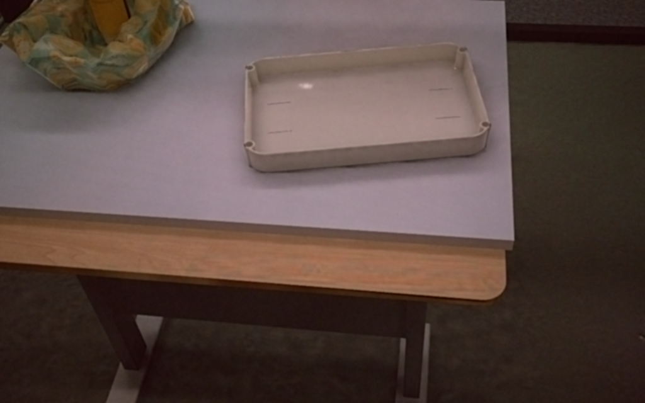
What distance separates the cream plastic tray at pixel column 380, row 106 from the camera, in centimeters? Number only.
103.5

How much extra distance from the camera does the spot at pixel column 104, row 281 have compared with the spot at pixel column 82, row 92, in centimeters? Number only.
18.8

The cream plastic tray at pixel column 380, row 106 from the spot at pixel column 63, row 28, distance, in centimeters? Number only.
48.8

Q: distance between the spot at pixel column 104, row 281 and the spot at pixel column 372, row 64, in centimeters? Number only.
60.4

